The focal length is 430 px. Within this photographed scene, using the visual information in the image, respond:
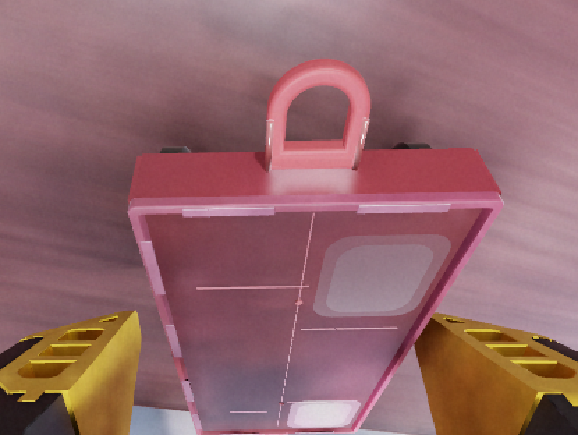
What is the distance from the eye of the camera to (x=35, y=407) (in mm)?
73

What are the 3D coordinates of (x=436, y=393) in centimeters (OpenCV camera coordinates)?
(4.6, 5.6, 13.6)

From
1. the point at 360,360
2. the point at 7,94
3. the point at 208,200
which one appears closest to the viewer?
the point at 208,200

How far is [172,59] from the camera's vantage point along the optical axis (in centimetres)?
10.6

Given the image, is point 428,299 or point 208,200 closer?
point 208,200

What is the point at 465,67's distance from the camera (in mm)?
117

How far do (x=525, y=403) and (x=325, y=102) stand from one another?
0.09 metres

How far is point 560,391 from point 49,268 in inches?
6.51

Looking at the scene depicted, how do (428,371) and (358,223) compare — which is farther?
(428,371)

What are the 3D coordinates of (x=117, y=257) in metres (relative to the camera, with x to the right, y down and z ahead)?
(-0.066, 0.015, 0.158)

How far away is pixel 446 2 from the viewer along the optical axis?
0.343 feet

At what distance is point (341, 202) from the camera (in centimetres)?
8.4

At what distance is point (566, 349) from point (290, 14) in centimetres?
10.9

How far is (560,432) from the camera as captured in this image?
0.281ft

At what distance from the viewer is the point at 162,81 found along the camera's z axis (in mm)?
110

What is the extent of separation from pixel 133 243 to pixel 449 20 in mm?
118

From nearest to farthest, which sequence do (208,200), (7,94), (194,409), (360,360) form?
(208,200)
(7,94)
(360,360)
(194,409)

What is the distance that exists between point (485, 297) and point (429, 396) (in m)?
0.08

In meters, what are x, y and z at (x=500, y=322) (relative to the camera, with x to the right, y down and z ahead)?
(0.103, 0.053, 0.219)

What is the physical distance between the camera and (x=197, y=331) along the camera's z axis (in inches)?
4.66

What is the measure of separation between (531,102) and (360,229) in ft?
0.23

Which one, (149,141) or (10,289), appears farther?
(10,289)

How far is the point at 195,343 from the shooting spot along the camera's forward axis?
0.406ft
